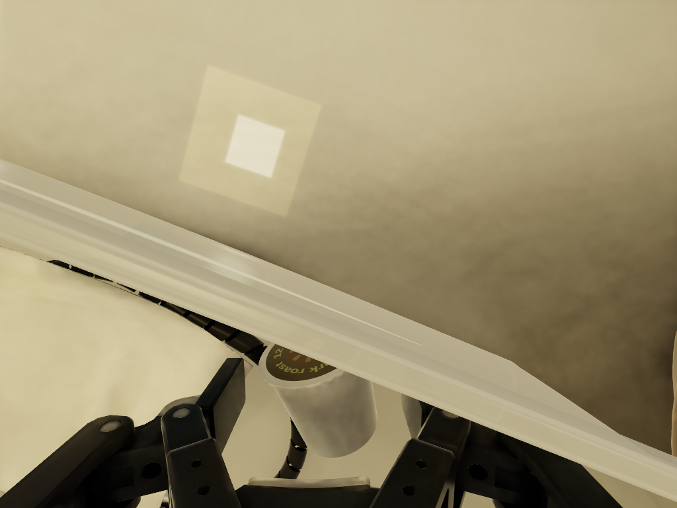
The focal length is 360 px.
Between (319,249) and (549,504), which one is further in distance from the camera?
(319,249)

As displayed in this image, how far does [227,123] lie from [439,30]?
104mm

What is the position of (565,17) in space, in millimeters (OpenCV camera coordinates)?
(99, -103, 155)

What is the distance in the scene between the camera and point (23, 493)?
81mm

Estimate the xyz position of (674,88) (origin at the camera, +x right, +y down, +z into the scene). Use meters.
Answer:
(0.150, -0.074, 0.159)

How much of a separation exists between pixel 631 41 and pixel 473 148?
79 mm

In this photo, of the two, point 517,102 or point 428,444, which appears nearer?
point 428,444

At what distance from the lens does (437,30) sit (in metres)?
0.157

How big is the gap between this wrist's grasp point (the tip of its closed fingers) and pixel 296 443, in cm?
4.7

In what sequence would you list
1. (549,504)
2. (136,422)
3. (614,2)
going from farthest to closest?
(136,422) > (614,2) > (549,504)

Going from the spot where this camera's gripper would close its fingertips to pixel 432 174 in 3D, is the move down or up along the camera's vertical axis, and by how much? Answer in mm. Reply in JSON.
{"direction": "up", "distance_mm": 91}

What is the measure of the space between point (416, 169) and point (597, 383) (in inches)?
5.75

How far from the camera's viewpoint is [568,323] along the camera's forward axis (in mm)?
180

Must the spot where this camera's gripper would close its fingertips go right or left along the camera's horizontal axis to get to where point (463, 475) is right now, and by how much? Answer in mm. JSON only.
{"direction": "right", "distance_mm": 44}

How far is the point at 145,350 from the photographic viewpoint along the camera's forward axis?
17.4 centimetres

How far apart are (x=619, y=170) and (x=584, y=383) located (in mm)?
108

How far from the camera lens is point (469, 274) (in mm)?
176

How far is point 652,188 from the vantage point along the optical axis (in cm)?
16.7

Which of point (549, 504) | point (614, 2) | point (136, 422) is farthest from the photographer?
point (136, 422)

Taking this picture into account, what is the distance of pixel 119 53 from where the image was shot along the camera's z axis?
16.2 centimetres

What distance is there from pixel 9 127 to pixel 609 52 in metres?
0.276

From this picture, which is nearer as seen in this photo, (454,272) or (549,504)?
(549,504)

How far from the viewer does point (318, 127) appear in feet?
0.543

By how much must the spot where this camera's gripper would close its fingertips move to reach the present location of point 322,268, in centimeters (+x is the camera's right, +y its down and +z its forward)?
(-0.1, -4.7, 1.3)

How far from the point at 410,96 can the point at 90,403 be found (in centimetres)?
21.4

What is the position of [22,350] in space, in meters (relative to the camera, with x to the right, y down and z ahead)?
(-0.152, 0.047, 0.172)

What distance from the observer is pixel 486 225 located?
0.172 metres
